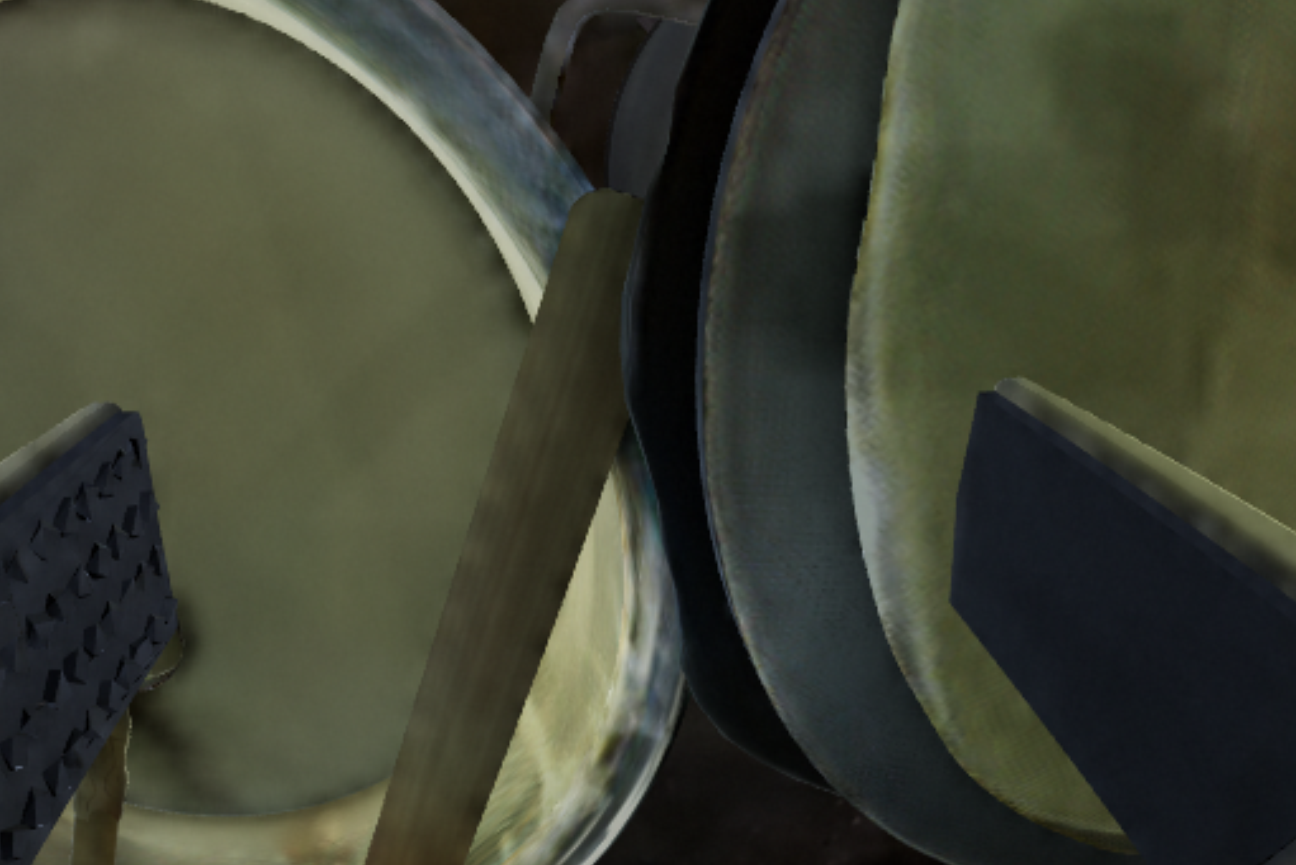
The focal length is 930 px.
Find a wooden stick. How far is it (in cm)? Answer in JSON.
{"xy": [470, 665], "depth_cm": 32.3}
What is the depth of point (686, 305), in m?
0.228
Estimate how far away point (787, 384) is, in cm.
20.7
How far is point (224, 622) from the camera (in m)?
0.454
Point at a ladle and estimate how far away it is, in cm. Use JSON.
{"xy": [92, 805], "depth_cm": 41.8}
